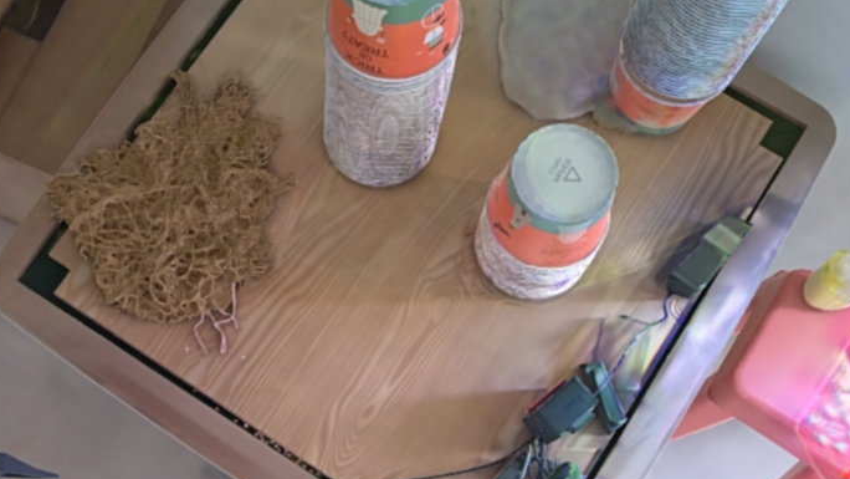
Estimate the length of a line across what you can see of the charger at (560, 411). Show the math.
Real span ≈ 6.7 cm
Endpoints: (545, 393), (577, 431)
Apparent span = sqrt((577 - 545)^2 + (431 - 393)^2) = 50 px
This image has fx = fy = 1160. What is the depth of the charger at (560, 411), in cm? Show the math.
Depth = focal length * real span / apparent span = 1160 * 6.7 / 50 = 155.4 cm
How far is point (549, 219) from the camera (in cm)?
139.0
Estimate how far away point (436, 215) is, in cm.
167.0
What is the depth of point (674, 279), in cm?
160.1
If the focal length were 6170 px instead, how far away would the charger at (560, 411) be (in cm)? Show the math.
Depth = focal length * real span / apparent span = 6170 * 6.7 / 50 = 826.8 cm
